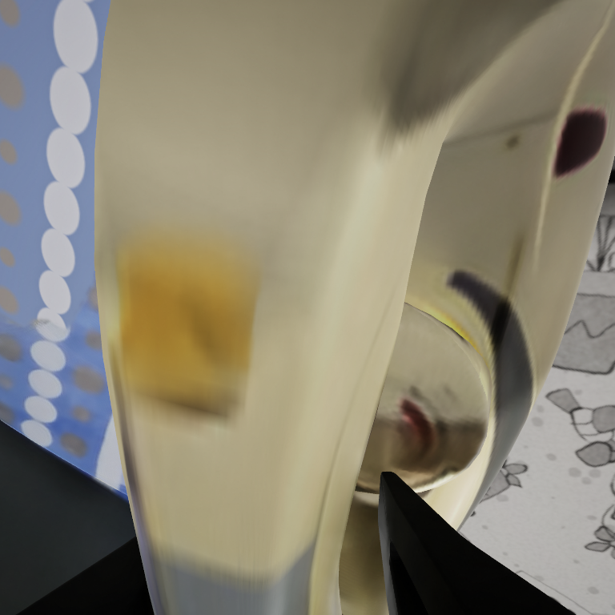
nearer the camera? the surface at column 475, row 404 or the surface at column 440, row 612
The surface at column 440, row 612 is in front.

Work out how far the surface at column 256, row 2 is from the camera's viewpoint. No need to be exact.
Approximately 4 centimeters.

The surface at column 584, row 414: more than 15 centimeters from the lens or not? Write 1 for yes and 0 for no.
1

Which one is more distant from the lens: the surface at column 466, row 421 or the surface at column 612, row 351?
Looks like the surface at column 612, row 351.

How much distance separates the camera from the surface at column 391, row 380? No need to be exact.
Roughly 11 centimeters from the viewpoint.

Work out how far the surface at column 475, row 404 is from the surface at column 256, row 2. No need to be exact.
I'd say 9 centimeters.

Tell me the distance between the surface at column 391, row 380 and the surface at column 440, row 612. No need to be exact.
It comes to 5 centimeters.

